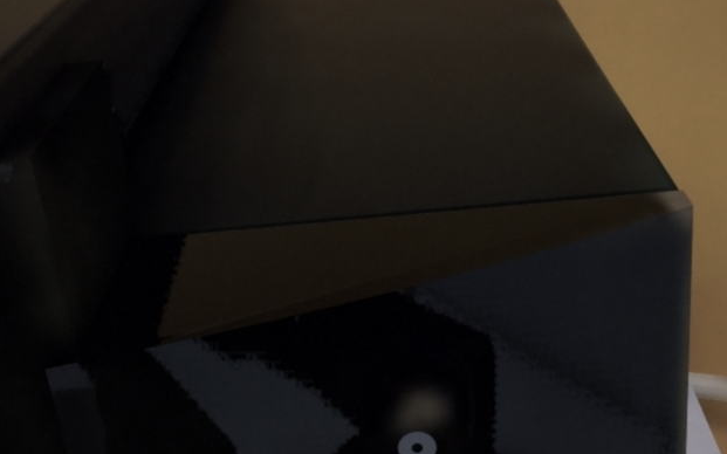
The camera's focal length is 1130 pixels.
Estimate the distance from the camera to pixel <535, 57>. I need it in m. Answer in JSON. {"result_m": 0.173}
How far does pixel <664, 104> lie from the point of view of this shot, in m? Answer in JSON. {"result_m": 0.618}
Are the camera and pixel <637, 117> less than 1.3 meters apart? Answer in JSON. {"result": true}
